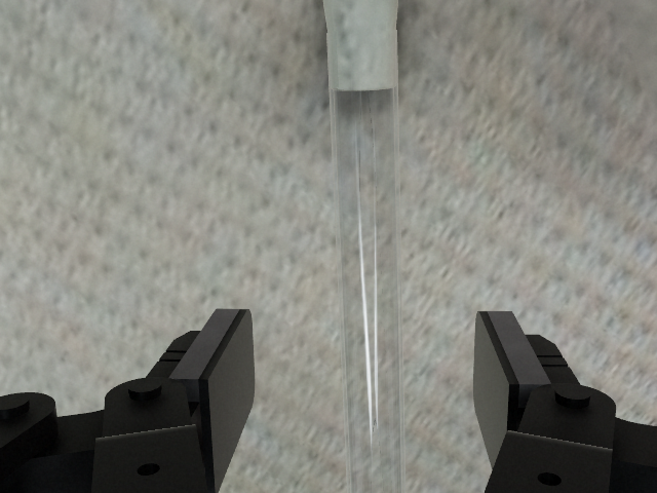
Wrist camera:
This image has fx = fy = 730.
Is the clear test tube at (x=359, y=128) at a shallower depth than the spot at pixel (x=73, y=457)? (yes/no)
No
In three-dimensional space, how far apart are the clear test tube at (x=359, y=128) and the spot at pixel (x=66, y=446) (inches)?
Approx. 4.5 inches
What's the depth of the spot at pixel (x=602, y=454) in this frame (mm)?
Approx. 83 millimeters
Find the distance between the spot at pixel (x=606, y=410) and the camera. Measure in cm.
Approx. 10.4 centimeters
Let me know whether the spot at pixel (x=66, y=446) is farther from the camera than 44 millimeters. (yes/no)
Yes
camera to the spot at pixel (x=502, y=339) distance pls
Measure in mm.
Approx. 132 millimeters
